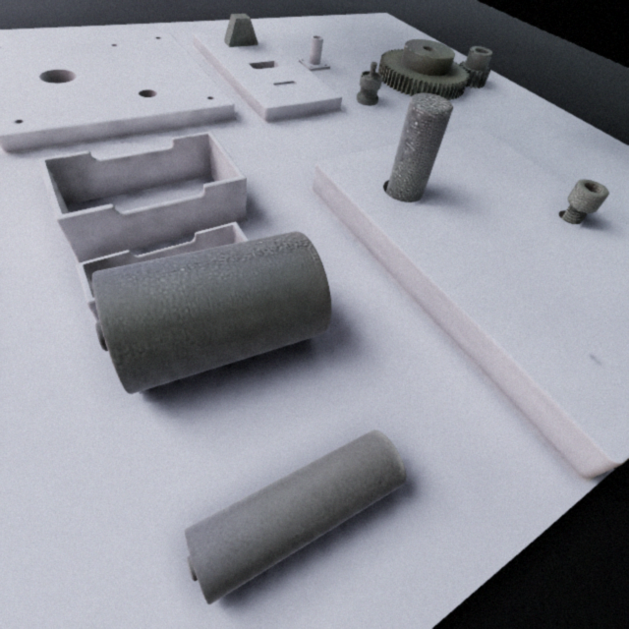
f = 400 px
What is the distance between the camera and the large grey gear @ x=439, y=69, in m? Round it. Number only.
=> 0.27
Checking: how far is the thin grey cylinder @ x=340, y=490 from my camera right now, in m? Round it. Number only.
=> 0.09
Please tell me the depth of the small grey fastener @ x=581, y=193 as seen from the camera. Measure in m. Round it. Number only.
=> 0.16
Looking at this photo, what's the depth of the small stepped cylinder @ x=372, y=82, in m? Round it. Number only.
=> 0.24
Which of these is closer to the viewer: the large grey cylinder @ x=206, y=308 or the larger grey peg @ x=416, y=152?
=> large grey cylinder
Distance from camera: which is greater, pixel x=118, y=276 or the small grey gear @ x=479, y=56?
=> small grey gear @ x=479, y=56
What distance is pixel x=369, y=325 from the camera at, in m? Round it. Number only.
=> 0.14
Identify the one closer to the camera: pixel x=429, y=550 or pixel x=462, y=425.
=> pixel x=429, y=550
